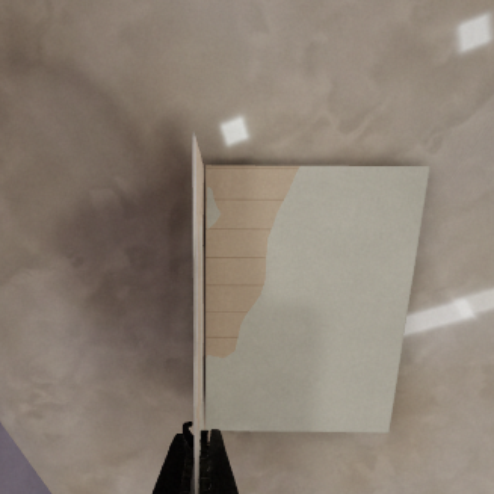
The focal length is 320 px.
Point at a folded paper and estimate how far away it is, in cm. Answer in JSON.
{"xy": [308, 298], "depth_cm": 14.4}
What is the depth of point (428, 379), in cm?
16.6
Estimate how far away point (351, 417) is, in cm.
15.8
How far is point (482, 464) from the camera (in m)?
0.184
